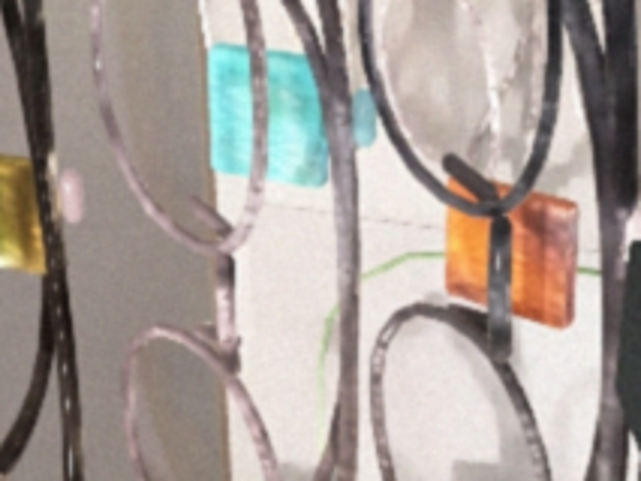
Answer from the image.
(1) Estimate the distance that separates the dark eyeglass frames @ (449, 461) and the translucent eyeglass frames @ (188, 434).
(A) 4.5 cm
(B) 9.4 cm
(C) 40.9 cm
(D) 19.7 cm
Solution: (A)
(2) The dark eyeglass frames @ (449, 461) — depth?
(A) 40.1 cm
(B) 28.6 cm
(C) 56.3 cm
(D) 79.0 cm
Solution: (B)
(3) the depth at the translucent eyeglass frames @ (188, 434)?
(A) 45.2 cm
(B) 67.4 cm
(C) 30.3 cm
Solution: (C)
